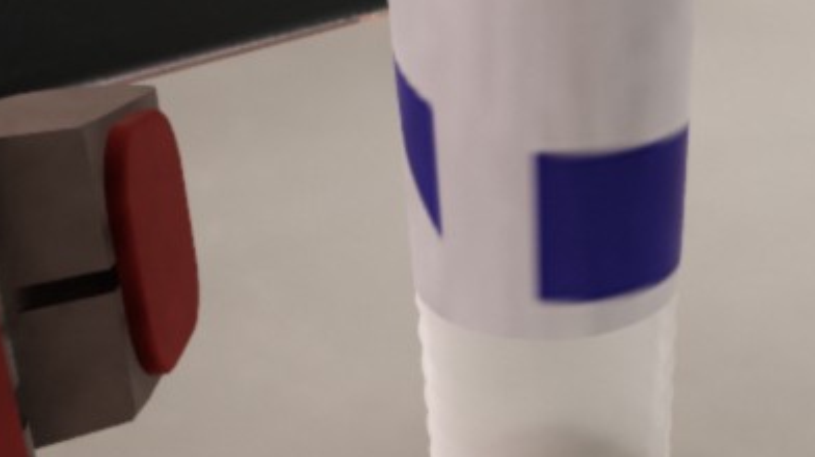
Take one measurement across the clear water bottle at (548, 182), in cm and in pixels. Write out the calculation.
True size ≈ 5.7 cm
Edges: (405, 182), (685, 182)
Size in the image = 685 − 405 = 280 px
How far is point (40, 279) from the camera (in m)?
0.106
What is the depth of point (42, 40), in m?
0.521
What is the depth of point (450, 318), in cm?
21.1
